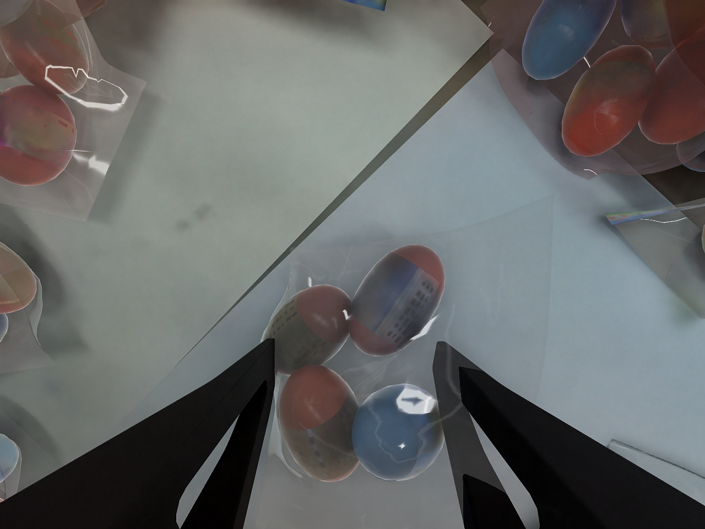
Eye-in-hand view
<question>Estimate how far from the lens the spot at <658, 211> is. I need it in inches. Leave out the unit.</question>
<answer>5</answer>
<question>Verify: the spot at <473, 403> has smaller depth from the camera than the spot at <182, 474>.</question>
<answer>No</answer>
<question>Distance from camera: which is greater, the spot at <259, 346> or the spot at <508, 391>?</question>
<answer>spot at <259, 346></answer>
